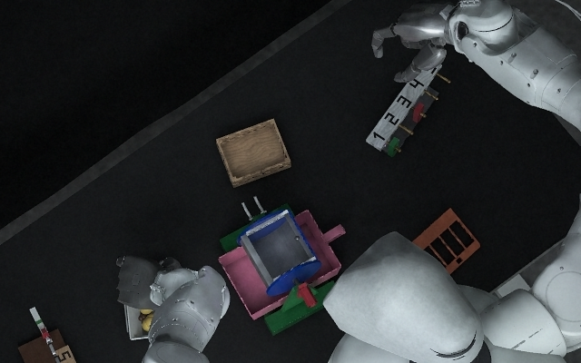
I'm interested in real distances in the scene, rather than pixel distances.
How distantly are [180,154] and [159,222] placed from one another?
13.5cm

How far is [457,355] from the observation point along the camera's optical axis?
287.7 cm

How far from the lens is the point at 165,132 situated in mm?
3735

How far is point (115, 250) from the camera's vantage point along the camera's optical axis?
366.8 centimetres

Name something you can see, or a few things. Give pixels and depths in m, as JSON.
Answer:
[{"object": "rotating drum", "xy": [285, 259], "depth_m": 3.579}, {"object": "wooden stand", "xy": [53, 343], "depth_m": 3.600}, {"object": "grating", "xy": [427, 234], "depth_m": 3.635}, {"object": "crate", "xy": [260, 138], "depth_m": 3.723}]

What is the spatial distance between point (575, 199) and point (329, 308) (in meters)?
0.87

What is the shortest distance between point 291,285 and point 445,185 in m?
0.36

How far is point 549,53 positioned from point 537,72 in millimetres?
38

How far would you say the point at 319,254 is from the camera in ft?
11.99

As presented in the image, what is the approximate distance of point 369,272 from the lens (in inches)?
114.61

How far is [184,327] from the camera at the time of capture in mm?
3183

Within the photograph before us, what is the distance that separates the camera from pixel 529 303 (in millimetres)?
3035

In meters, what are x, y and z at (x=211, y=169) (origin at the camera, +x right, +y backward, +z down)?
(-0.143, -3.713, -0.022)

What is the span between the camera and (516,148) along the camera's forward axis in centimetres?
371.8

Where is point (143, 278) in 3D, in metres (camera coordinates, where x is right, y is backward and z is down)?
(-0.247, -3.424, 0.163)
